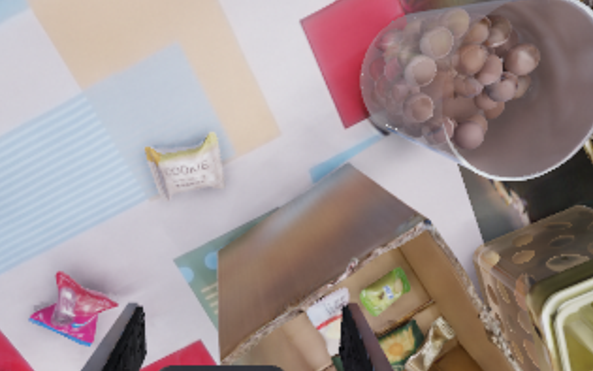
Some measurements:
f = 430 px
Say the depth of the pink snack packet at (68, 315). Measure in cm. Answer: 34.9 cm
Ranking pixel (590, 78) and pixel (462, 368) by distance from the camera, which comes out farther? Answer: pixel (462, 368)
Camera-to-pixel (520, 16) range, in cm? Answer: 29.4 cm
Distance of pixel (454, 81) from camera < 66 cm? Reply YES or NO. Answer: YES
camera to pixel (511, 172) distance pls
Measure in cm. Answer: 27.5 cm
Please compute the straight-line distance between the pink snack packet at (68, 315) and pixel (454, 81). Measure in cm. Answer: 35.6 cm
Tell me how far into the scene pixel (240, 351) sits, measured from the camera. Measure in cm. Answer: 24.5 cm
